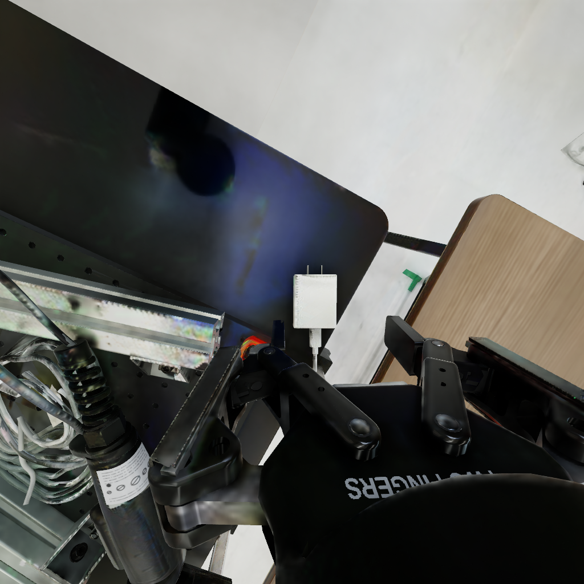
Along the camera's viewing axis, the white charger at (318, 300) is 214 millimetres out.
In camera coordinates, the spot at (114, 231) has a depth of 224 millimetres.
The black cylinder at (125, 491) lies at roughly 195 millimetres from the camera.
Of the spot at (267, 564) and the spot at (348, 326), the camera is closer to the spot at (348, 326).
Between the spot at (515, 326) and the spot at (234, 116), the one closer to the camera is the spot at (515, 326).
